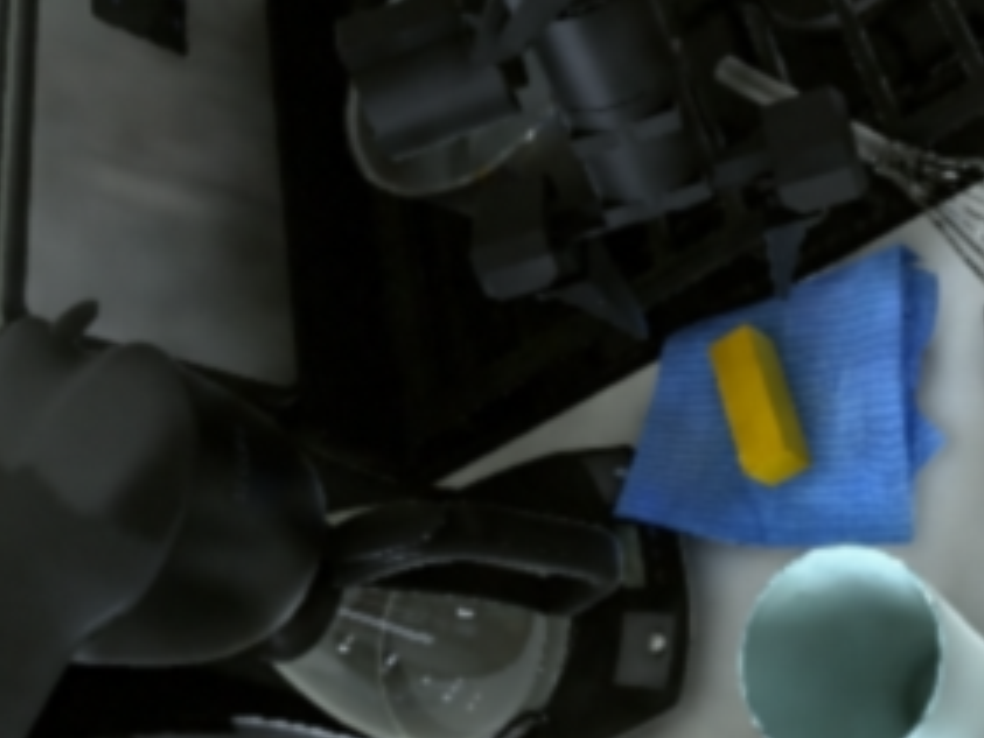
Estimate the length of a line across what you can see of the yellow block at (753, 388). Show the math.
Real size ≈ 8.5 cm
Endpoints: (735, 331), (781, 478)
Size in the image = √((781 - 735)² + (478 - 331)²) = 154 px
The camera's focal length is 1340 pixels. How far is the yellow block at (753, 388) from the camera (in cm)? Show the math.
Depth = focal length × real size / size in the image = 1340 × 8.5 / 154 = 74.0 cm
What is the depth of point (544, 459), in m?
0.759
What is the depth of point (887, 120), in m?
0.716
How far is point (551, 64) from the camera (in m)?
0.562
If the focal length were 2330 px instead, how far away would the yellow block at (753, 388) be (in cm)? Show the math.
Depth = focal length × real size / size in the image = 2330 × 8.5 / 154 = 128.6 cm
